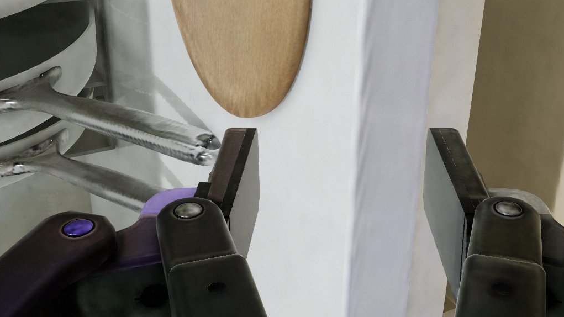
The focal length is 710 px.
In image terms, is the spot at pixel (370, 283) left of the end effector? No
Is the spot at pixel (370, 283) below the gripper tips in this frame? Yes
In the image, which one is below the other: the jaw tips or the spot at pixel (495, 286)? The spot at pixel (495, 286)
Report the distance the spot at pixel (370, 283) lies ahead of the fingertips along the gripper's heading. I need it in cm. 10.9 centimeters
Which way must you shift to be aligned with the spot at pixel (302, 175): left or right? Left
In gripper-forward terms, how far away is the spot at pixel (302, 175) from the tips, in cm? 14.1 centimeters
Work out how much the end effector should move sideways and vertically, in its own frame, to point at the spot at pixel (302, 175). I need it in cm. Left by 1.3 centimeters; down by 8.3 centimeters
